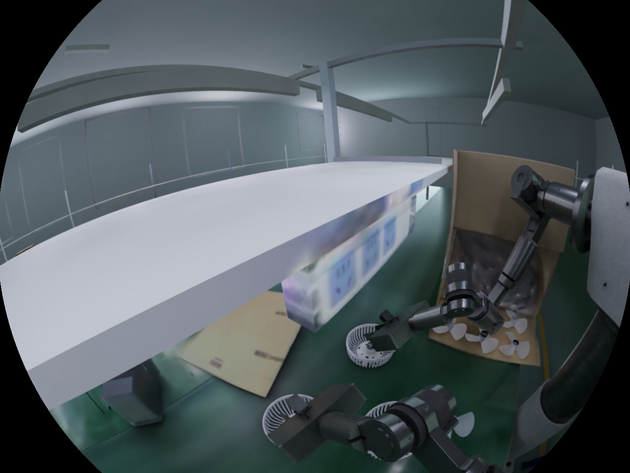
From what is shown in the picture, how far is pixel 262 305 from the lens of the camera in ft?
3.015

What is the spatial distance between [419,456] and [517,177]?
64.7 cm

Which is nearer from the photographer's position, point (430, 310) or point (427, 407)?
point (427, 407)

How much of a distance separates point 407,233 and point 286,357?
58.8 cm

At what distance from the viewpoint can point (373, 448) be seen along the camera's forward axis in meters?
0.147

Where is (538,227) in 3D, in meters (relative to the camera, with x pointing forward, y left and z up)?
(0.391, -0.634, 0.026)

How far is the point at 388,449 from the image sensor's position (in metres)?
0.131

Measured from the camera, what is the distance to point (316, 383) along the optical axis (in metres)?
0.548

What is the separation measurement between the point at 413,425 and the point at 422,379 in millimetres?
479

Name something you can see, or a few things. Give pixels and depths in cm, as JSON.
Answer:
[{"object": "white fan blade", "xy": [488, 347], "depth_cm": 50.3}, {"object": "white fan housing", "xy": [286, 397], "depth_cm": 45.7}]

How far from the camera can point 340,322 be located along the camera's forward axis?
0.794 metres

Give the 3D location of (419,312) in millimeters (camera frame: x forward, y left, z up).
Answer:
(441, -237, -173)

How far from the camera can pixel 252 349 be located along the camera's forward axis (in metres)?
0.677

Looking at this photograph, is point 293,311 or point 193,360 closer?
point 293,311

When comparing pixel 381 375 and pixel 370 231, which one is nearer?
pixel 370 231

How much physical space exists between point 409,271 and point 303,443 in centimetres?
101.1

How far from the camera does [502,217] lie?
1.911ft

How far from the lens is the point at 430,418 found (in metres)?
0.146
